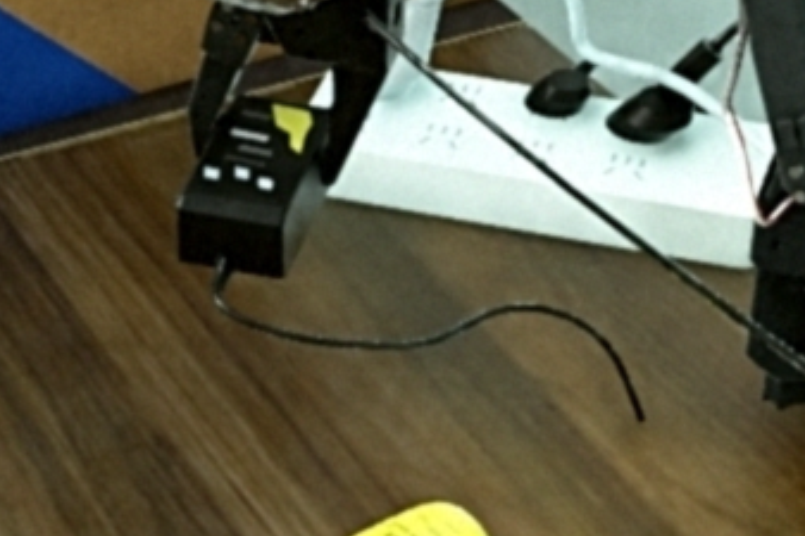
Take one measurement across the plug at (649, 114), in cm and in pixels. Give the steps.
True size ≈ 2.6 cm
Endpoints: (633, 94), (670, 140)
Size in the image = √((670 − 633)² + (140 − 94)²) = 59 px
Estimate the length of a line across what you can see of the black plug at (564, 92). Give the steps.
True size ≈ 3.1 cm
Endpoints: (524, 107), (590, 83)
Size in the image = √((590 − 524)² + (107 − 83)²) = 70 px
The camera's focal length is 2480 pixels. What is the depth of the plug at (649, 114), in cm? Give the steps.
Distance from the camera = focal length × true size ÷ size in the image = 2480 × 2.6 ÷ 59 = 109.3 cm
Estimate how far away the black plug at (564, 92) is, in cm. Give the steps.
Distance from the camera = focal length × true size ÷ size in the image = 2480 × 3.1 ÷ 70 = 109.8 cm
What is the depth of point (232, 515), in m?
0.92
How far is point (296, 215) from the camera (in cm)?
93.7
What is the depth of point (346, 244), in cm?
106.7
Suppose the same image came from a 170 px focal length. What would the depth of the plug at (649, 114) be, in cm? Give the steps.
Distance from the camera = focal length × true size ÷ size in the image = 170 × 2.6 ÷ 59 = 7.5 cm
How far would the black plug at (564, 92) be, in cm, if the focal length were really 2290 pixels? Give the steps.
Distance from the camera = focal length × true size ÷ size in the image = 2290 × 3.1 ÷ 70 = 101.4 cm
